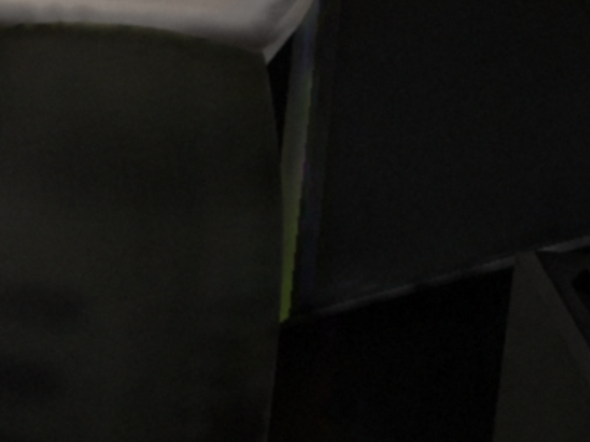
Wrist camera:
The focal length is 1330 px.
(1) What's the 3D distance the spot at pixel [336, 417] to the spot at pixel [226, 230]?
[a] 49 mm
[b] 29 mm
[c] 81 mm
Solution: b
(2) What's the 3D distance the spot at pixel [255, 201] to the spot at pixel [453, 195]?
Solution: 18 mm
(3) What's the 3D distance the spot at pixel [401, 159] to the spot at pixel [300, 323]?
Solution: 19 mm
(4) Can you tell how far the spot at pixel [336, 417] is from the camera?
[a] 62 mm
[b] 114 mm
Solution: b
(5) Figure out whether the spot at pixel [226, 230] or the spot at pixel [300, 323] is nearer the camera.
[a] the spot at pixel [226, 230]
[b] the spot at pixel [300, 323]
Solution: a
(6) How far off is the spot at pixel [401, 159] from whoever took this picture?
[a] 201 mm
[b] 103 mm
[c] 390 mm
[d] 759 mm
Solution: b
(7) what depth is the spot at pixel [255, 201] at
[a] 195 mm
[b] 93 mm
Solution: b
